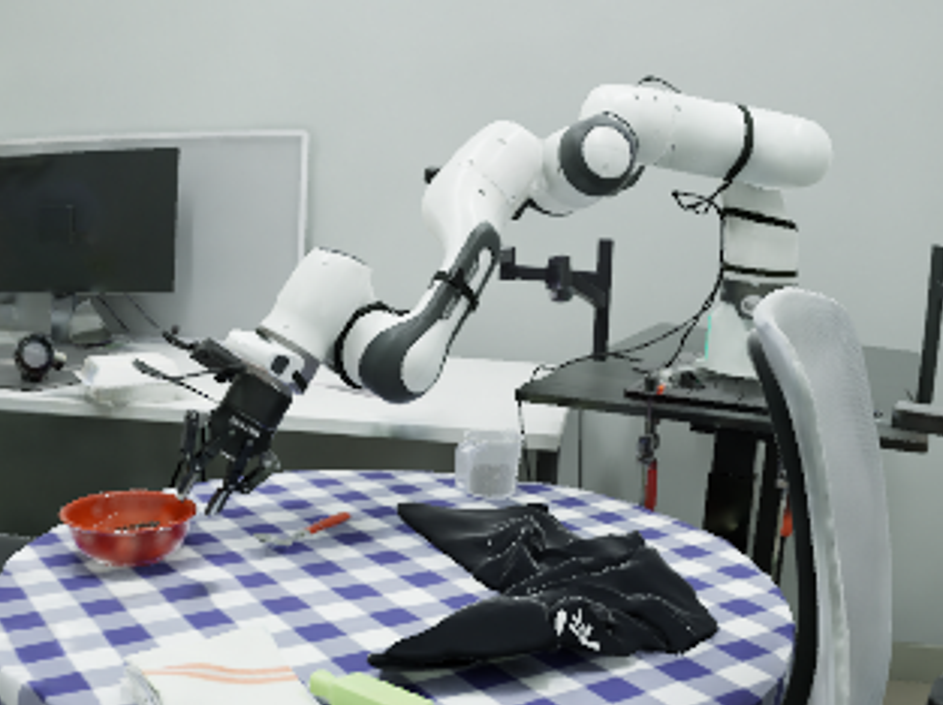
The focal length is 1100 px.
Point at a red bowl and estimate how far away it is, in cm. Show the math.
Position in the image: (152, 549)
Edge pixels: (69, 528), (189, 528)
Size in the image = 189 − 69 = 120 px
True size ≈ 13.9 cm
Depth = focal length × true size / size in the image = 1100 × 13.9 / 120 = 127.4 cm
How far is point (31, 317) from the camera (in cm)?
289.1
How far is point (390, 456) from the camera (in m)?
2.819
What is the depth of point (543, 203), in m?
1.470
